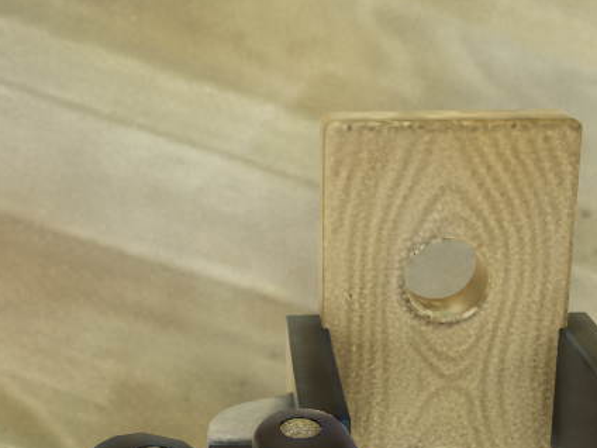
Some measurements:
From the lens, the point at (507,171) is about 0.154 metres away.
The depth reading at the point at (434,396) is 0.165 metres.
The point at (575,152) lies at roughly 0.154 metres from the camera.
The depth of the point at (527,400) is 0.166 metres.
